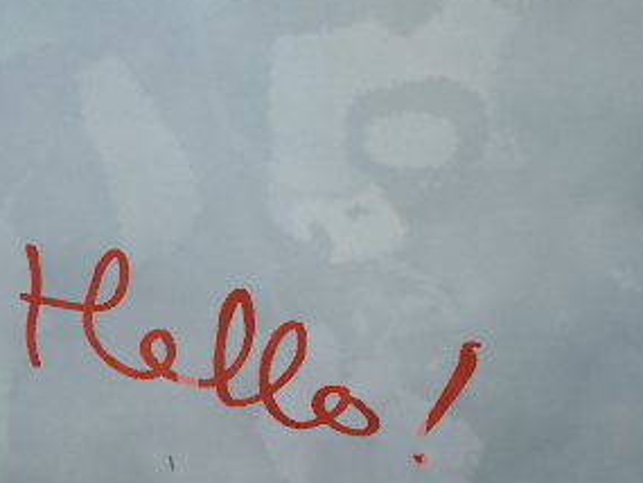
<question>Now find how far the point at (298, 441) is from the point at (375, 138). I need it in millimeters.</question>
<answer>135 mm</answer>
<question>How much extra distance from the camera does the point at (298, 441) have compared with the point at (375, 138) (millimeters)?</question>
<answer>72 mm</answer>
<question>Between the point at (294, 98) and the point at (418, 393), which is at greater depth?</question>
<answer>The point at (418, 393)</answer>
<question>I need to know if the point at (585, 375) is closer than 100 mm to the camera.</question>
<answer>No</answer>
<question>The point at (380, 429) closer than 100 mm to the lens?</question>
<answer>No</answer>
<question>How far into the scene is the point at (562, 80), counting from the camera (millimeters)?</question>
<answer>259 mm</answer>
